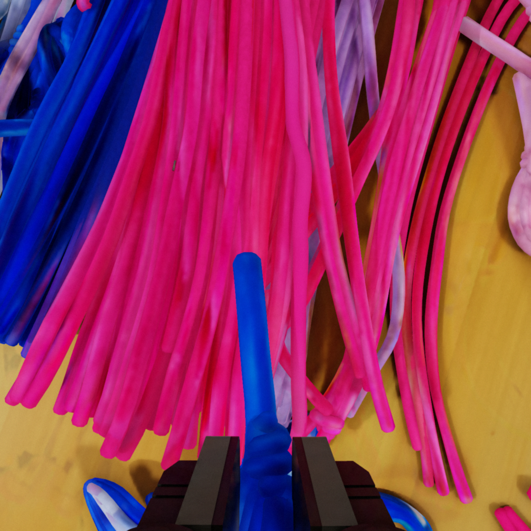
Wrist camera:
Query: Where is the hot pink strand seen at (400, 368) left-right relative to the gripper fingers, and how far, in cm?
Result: Right 6.9 cm
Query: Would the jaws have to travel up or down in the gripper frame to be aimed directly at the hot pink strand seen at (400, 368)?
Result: Down
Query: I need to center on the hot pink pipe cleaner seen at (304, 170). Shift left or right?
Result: Right
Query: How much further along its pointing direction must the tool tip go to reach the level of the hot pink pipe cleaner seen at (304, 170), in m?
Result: About 0.102 m
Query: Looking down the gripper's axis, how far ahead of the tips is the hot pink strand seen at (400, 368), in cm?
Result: About 16.8 cm
